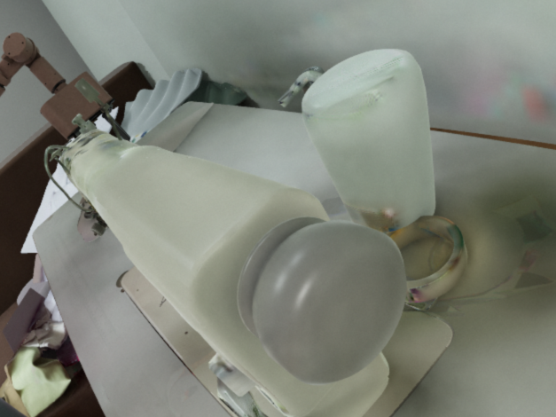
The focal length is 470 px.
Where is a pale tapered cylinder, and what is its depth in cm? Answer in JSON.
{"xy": [375, 165], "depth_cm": 39.8}
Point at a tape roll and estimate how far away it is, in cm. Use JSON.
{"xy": [434, 225], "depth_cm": 43.3}
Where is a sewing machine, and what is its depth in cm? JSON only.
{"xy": [293, 337], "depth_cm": 18.5}
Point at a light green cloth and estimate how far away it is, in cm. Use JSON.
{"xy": [40, 381], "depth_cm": 111.0}
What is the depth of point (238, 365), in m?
0.254
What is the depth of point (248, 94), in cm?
142.5
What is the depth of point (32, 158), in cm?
177.6
